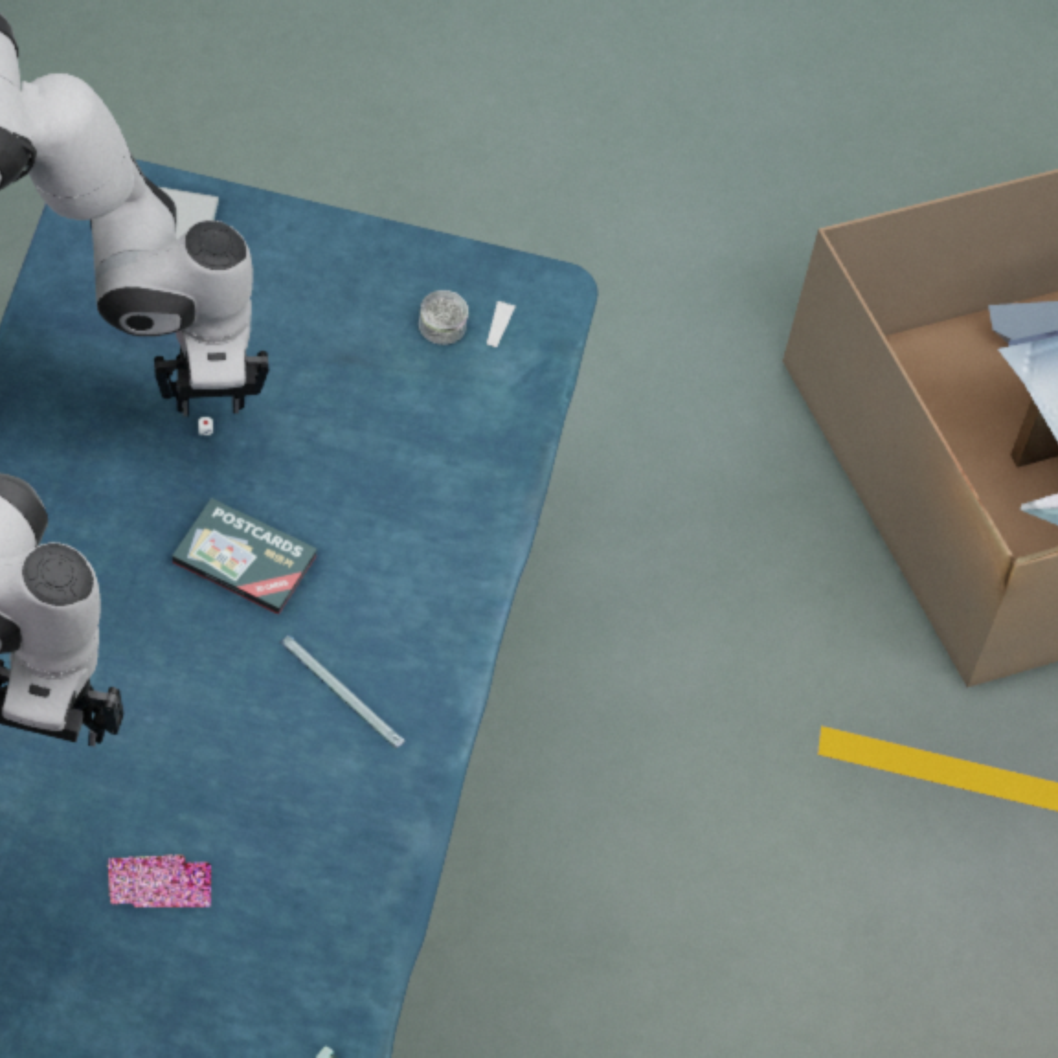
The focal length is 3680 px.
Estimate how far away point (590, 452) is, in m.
5.412
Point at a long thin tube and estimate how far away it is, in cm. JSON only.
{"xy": [395, 737], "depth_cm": 431.0}
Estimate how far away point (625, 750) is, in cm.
516.0
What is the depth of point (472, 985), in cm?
494.9
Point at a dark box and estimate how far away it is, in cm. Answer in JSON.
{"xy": [269, 557], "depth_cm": 440.6}
